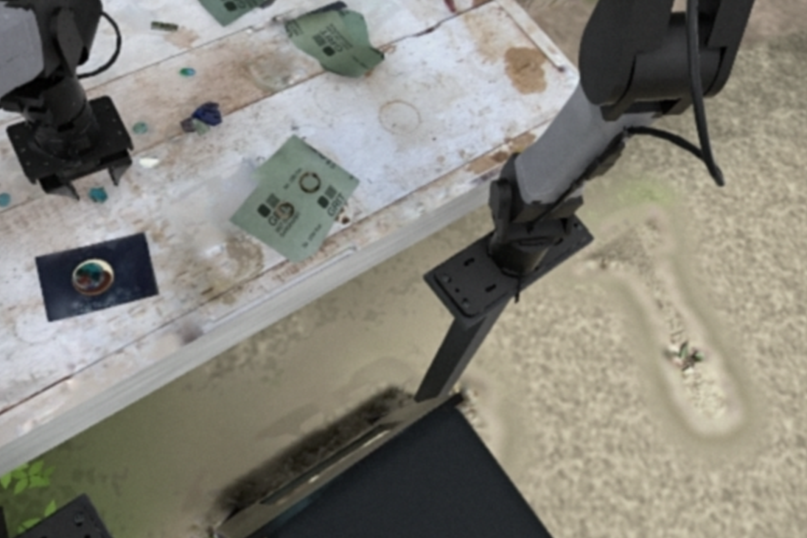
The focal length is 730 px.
will need to grip the flat green sandpaper sheet at (283,173), how wide is it Roughly 115 millimeters.
what is distance of the curled green sandpaper at (347,59) to the camera Roughly 961 millimeters.
